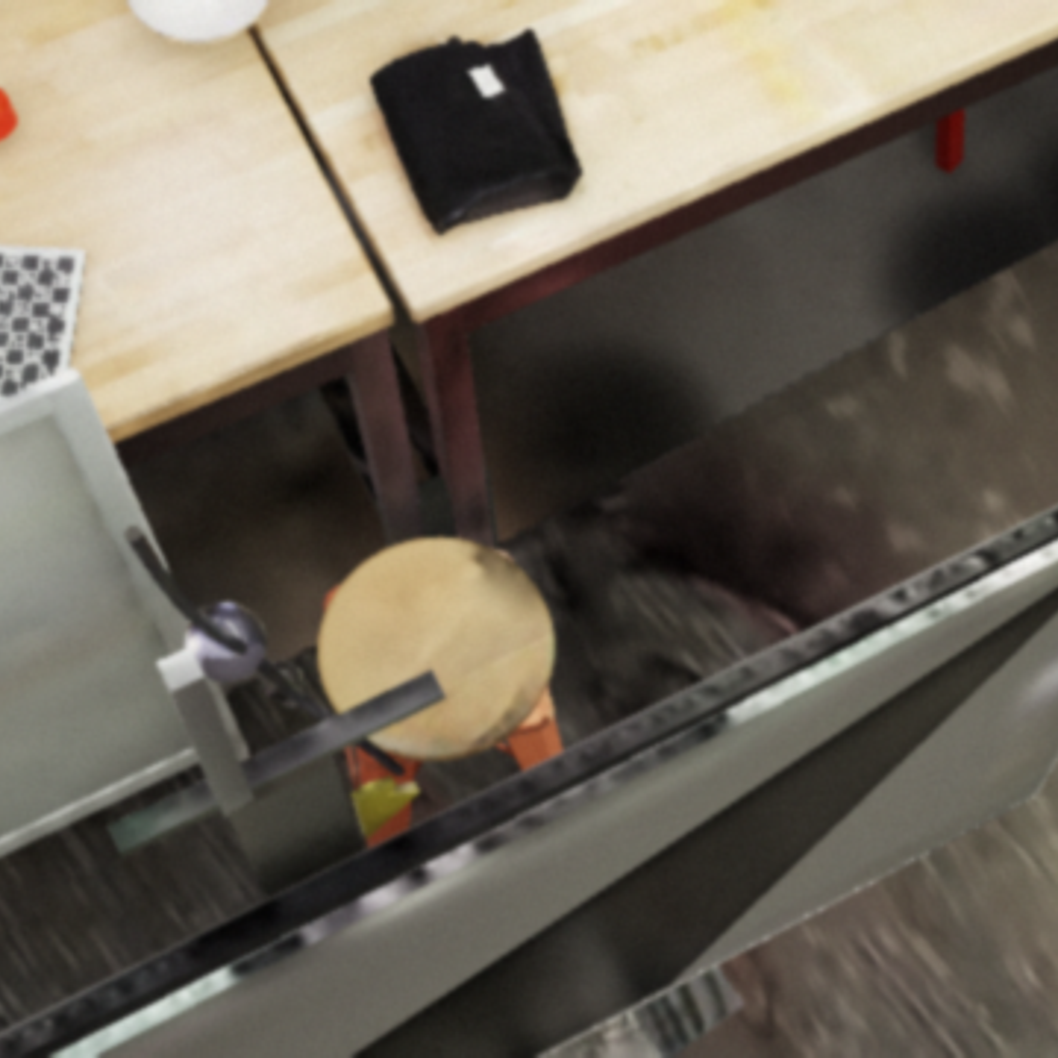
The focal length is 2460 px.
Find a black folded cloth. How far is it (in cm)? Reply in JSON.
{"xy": [477, 101], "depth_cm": 285.6}
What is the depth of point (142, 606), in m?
2.788
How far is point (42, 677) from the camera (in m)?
2.813
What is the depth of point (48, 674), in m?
2.815
